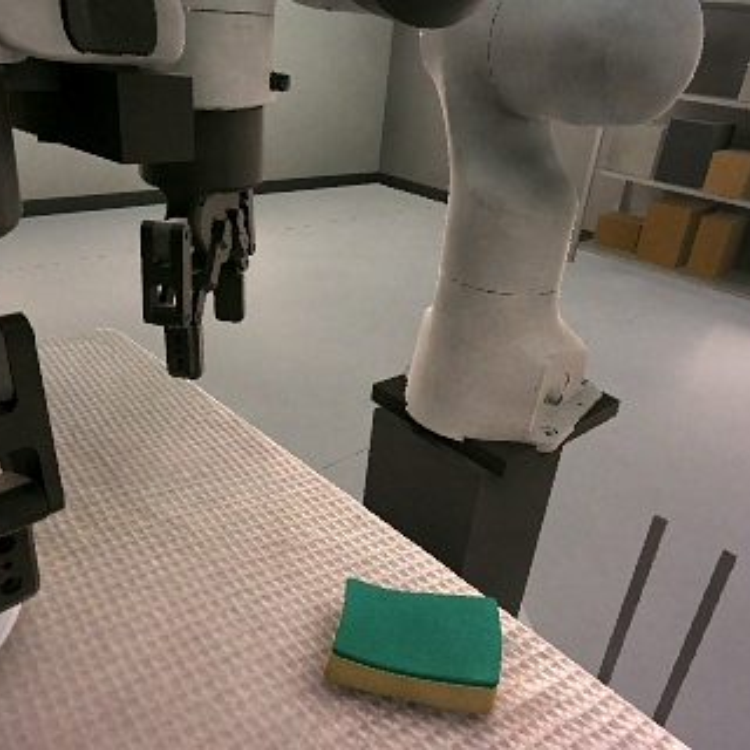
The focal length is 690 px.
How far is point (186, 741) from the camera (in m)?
0.356
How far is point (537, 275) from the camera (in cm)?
57.9
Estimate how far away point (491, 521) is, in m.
0.660
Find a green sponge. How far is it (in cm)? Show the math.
Location: (430, 655)
Opposite edges: (335, 631), (501, 659)
Apparent size = sqrt((501 - 335)^2 + (659 - 631)^2) = 168 px
True size ≈ 9.5 cm
Distance from the camera = focal length * true size / apparent size = 690 * 9.5 / 168 = 39.0 cm
